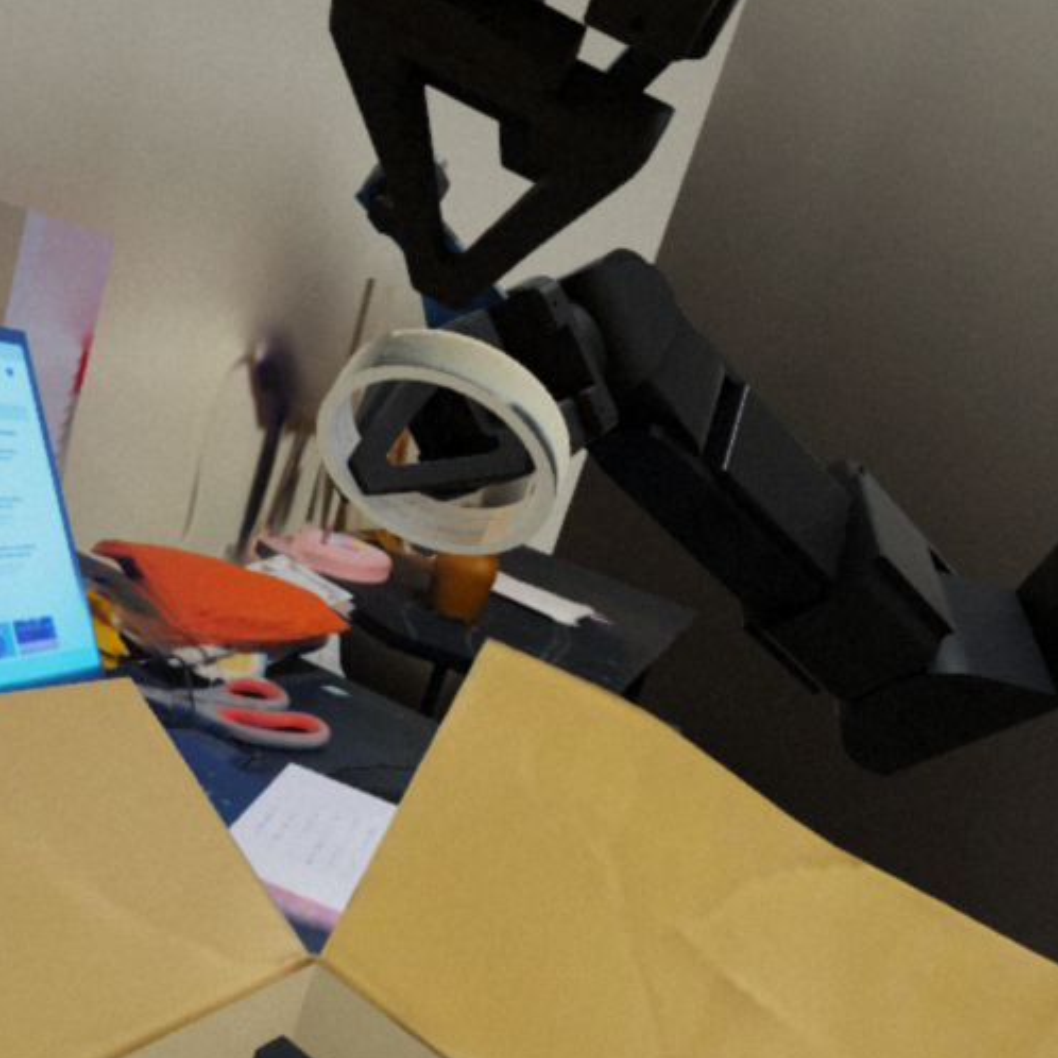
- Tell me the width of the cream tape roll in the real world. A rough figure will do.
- That'd be about 0.08 m.
